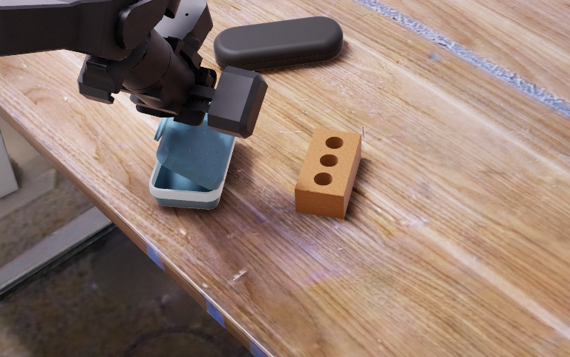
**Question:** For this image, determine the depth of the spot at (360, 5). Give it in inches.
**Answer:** 51.8 inches.

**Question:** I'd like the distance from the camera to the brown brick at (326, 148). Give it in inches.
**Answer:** 41.9 inches.

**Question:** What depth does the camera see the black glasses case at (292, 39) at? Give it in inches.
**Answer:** 47.6 inches.

